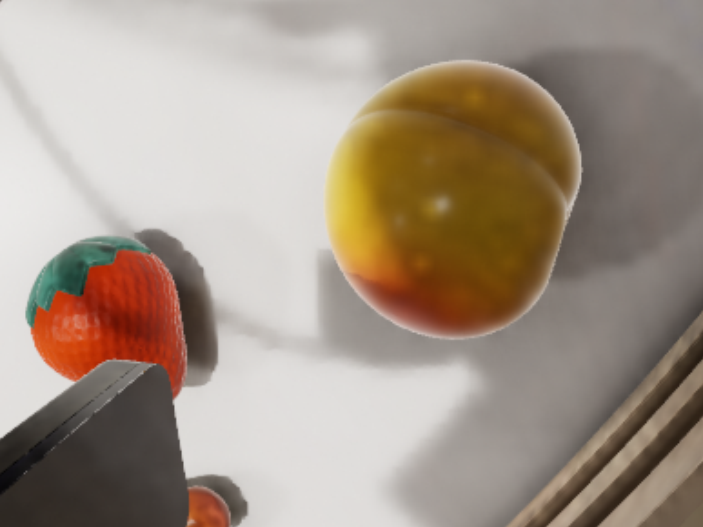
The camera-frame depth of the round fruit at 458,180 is 5 in.
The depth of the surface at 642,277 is 7 in.
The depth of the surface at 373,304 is 6 in.
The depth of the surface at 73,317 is 7 in.
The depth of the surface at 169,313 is 7 in.
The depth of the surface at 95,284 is 7 in.
